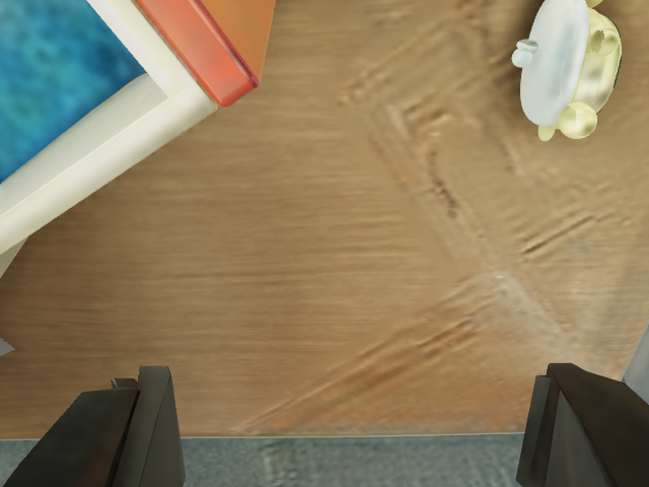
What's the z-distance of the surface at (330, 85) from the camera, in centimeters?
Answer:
Maybe 19.0 cm.
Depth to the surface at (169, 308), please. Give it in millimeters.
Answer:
That's 239 mm.
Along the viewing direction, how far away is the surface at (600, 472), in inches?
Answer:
It's 2.6 in away.
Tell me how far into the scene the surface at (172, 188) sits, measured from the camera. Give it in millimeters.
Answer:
Somewhere near 209 mm.
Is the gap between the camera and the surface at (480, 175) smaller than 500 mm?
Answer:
Yes.
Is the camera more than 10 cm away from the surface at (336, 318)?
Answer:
Yes.
